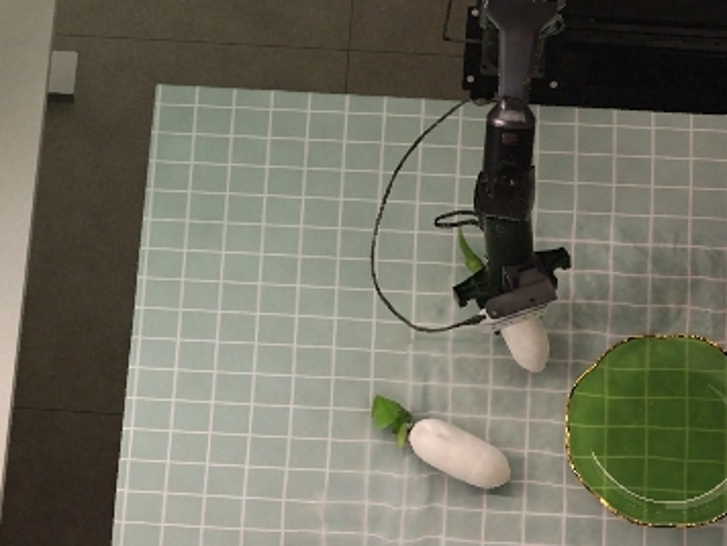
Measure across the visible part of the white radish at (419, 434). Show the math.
Physical size ≈ 18.6 cm
Edge pixels: (371, 410), (508, 478)
Apparent size = √((508 - 371)² + (478 - 410)²) = 153 px
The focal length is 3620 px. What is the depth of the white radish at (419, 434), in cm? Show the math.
Depth = focal length · physical size / apparent size = 3620 · 18.6 / 153 = 440.1 cm
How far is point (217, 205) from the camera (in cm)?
451.2
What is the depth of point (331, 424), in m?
4.381
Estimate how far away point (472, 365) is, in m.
4.398
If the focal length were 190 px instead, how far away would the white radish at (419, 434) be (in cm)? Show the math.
Depth = focal length · physical size / apparent size = 190 · 18.6 / 153 = 23.1 cm
